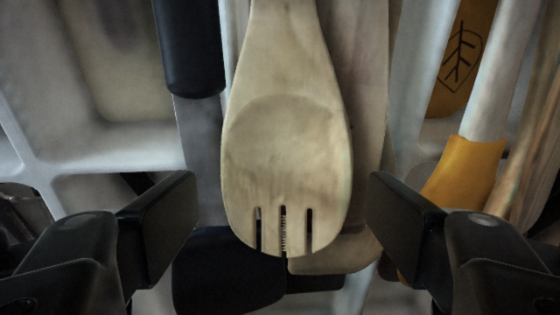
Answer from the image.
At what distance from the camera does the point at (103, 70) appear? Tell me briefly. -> 129 millimetres from the camera.
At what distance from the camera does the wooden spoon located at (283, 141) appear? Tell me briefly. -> 106 millimetres from the camera.
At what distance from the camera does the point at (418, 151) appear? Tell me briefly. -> 129 millimetres from the camera.
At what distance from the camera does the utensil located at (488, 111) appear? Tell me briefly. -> 113 millimetres from the camera.
